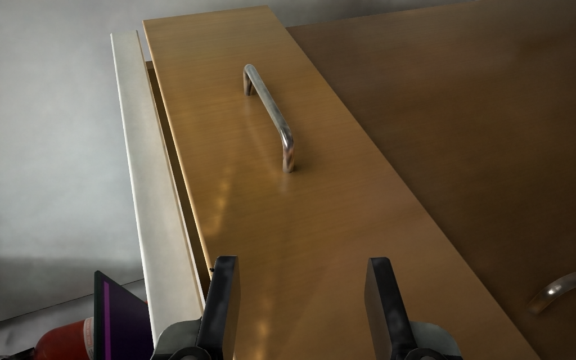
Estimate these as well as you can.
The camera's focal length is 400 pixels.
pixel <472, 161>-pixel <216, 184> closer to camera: pixel <216, 184>
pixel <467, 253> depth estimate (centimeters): 29
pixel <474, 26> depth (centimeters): 54
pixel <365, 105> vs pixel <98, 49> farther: pixel <98, 49>
